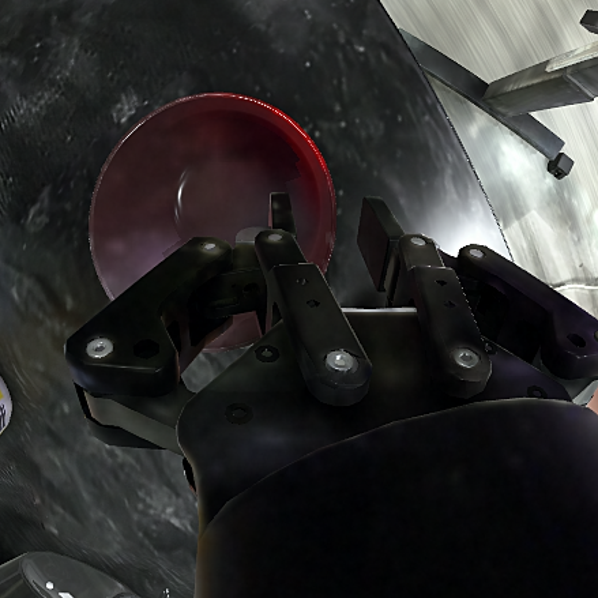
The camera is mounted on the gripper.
* **farther item, the spot at pixel (143,138) vs the spot at pixel (496,55):** The spot at pixel (496,55).
* **the spot at pixel (511,17) vs the spot at pixel (198,290) nearer:** The spot at pixel (198,290).
* **sensor-to-spot at pixel (51,172) distance:** 8.8 inches.
* **the spot at pixel (496,185) distance from lens:** 41.1 inches.
